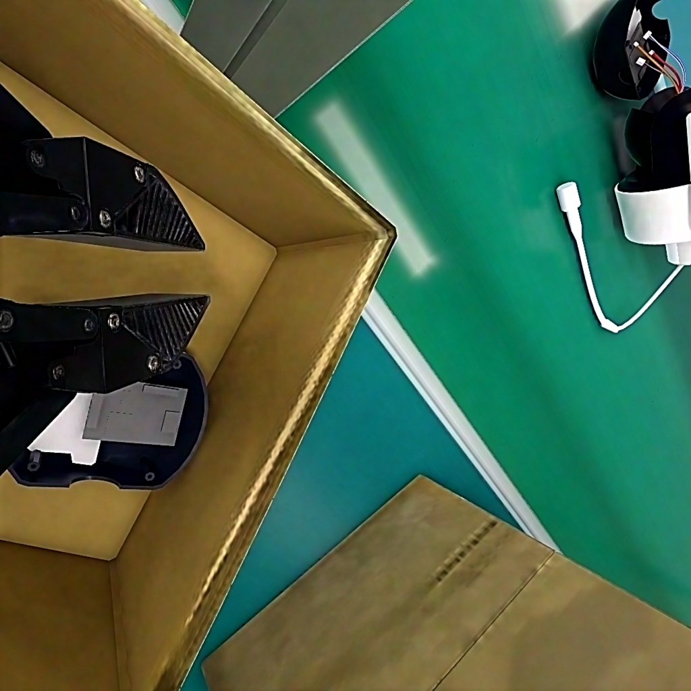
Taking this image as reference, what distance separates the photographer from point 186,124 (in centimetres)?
22.1

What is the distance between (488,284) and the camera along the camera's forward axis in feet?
1.618

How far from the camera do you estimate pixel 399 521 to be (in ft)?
1.376

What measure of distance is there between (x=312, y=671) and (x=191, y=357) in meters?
0.243

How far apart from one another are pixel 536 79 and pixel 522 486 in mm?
476

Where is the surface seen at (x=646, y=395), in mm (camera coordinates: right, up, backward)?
(468, -77, -703)

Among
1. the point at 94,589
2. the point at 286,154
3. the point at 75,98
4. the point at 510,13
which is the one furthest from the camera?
the point at 510,13

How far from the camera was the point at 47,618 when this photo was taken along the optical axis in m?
0.245

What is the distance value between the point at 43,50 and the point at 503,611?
423 mm

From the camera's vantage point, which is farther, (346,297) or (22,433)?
(346,297)

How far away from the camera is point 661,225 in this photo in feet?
1.706

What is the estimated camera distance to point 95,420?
0.895ft

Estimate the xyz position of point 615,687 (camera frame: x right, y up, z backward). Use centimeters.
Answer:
(15.0, -19.0, -25.1)

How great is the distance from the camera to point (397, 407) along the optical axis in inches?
17.41

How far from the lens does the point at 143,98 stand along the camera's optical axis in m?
0.216

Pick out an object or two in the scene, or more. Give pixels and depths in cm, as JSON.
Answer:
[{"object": "brown cardboard box", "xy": [407, 550], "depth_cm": 38.7}]

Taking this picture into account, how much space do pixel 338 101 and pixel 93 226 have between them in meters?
0.314

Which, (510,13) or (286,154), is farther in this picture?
(510,13)
